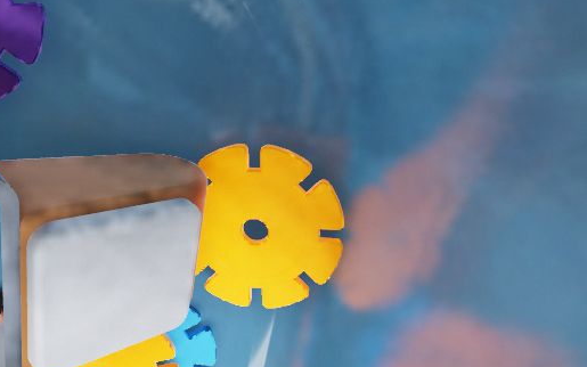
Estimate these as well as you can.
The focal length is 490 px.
From the viewpoint of this photo, the orange snowflake block @ (267, 204) is 87mm away.
Taking depth into account, the orange snowflake block @ (267, 204) and the spot at (96, 268) are 32mm apart.
From the spot at (320, 72) to the spot at (22, 278) it is 55mm.
Seen from the camera, of the spot at (120, 24) and the spot at (559, 95) the further one is the spot at (120, 24).
The camera sees the spot at (22, 278) at a depth of 60mm.
The camera sees the spot at (442, 113) at a depth of 62mm.
